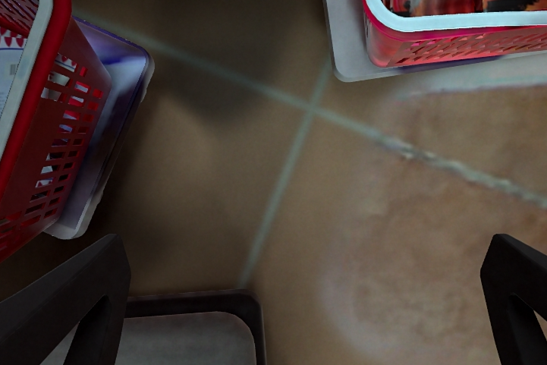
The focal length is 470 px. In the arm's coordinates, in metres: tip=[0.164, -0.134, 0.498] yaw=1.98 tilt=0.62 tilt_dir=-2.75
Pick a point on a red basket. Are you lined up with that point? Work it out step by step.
Red basket: at (21, 170)
Going straight down, the gripper lands at: (284, 200)
Error right in the image ≈ -0.201 m
Error up in the image ≈ 0.030 m
Image right, in the arm's axes = (cos(yaw), sin(yaw)) = (cos(1.98), sin(1.98)) = (-0.398, 0.917)
Image up, in the arm's axes = (-sin(yaw), cos(yaw)) = (-0.917, -0.398)
Move = error right × image right + error up × image up = -0.201 × (-0.398, 0.917) + 0.030 × (-0.917, -0.398) = (0.052, -0.196) m
New position = tip + move = (0.164, -0.134) + (0.052, -0.196) = (0.216, -0.330) m
Length of the move = √(0.052² + (-0.196)²) = 0.203 m
Lined up (within 0.02 m)? 0.203 ≥ 0.02, so no
